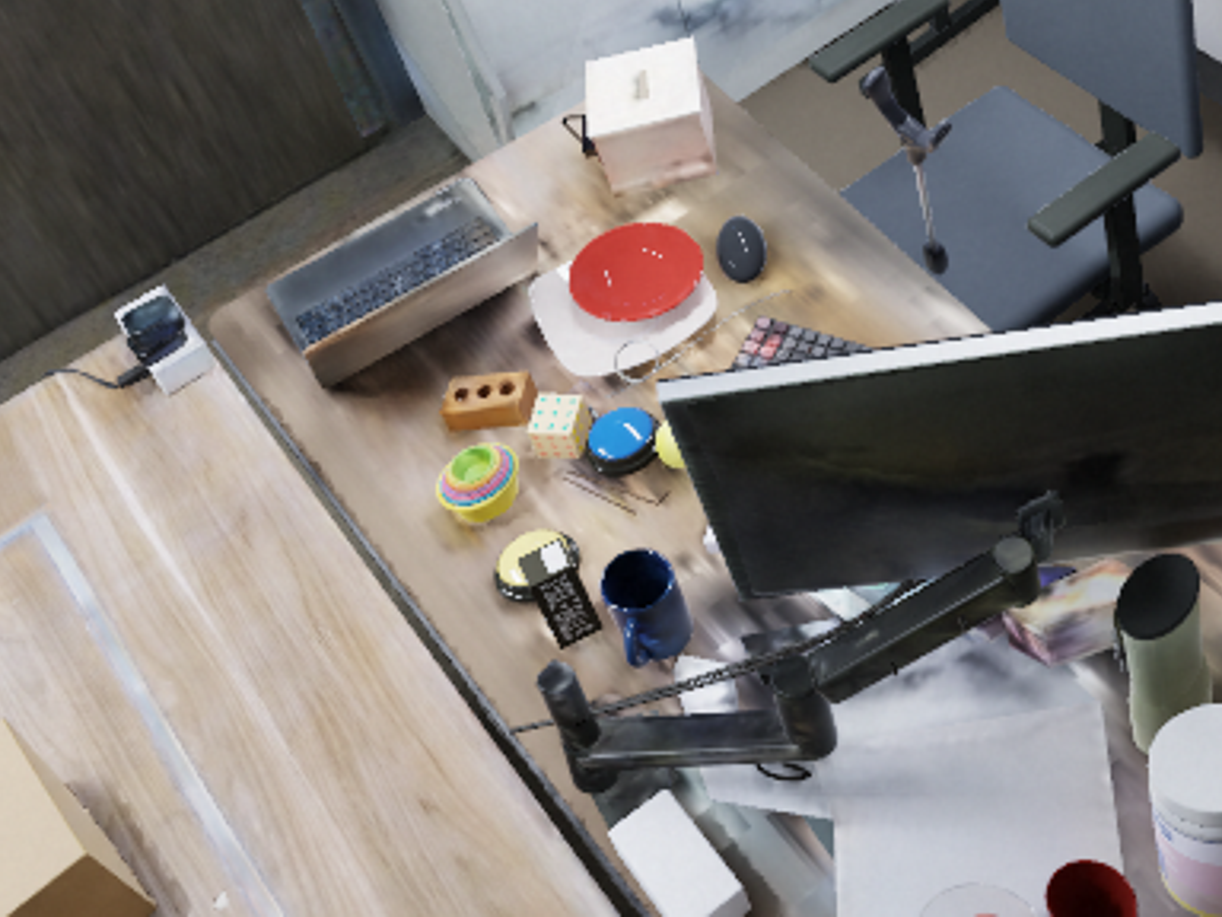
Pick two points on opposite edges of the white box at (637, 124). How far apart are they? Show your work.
Physical size ≈ 18.8 cm
Edges: (621, 54), (653, 190)
Size in the image = √((653 - 621)² + (190 - 54)²) = 140 px
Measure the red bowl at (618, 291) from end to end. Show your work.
Physical size ≈ 17.5 cm
Edges: (569, 272), (702, 272)
Size in the image = 702 - 569 = 133 px
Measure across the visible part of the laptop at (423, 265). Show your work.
Physical size ≈ 30.6 cm
Edges: (293, 339), (502, 222)
Size in the image = √((502 - 293)² + (339 - 222)²) = 240 px
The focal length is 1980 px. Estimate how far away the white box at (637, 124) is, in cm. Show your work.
Depth = focal length × physical size / size in the image = 1980 × 18.8 / 140 = 265.9 cm
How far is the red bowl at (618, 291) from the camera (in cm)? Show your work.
Depth = focal length × physical size / size in the image = 1980 × 17.5 / 133 = 260.5 cm
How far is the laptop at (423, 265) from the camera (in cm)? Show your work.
Depth = focal length × physical size / size in the image = 1980 × 30.6 / 240 = 252.4 cm
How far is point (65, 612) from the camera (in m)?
2.237
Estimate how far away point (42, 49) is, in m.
3.527
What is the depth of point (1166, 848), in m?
1.736
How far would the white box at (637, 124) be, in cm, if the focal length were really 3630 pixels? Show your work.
Depth = focal length × physical size / size in the image = 3630 × 18.8 / 140 = 487.5 cm
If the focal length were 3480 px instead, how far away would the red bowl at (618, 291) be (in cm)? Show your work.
Depth = focal length × physical size / size in the image = 3480 × 17.5 / 133 = 457.9 cm
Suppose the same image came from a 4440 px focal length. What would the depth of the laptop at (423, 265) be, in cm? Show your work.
Depth = focal length × physical size / size in the image = 4440 × 30.6 / 240 = 566.1 cm
